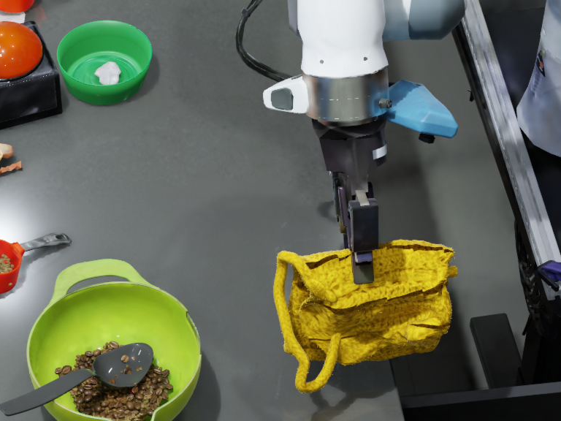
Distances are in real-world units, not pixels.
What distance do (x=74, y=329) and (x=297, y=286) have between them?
266 mm

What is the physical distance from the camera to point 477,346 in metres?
3.14

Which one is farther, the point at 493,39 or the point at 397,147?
the point at 397,147

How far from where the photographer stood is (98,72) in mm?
2354

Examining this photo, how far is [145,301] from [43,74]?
0.37 meters

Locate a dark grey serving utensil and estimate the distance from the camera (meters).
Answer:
(101, 368), 2.027 meters

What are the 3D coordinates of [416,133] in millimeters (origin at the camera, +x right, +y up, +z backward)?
(261, 148, -3580)

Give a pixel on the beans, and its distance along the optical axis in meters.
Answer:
(147, 397), 2.007 meters

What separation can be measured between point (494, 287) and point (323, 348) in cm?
138.2

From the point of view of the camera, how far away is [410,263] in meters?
1.94

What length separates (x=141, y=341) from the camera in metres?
2.07

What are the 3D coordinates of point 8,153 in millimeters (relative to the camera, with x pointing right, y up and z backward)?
(-330, 70, -2248)

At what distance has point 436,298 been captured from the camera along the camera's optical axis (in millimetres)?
1948

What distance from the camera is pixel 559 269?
2.20 metres

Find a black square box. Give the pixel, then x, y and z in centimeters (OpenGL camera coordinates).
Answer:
(14,92), at (-32.4, 14.4, -225.9)

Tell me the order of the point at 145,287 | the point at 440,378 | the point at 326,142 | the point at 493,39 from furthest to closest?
the point at 440,378
the point at 493,39
the point at 145,287
the point at 326,142

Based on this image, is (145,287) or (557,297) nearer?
(145,287)

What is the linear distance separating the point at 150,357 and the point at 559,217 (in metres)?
0.59

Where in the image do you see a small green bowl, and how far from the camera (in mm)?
(81, 80), 2361 mm

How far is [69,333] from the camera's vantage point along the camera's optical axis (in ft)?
6.73

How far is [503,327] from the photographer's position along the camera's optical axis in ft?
10.33
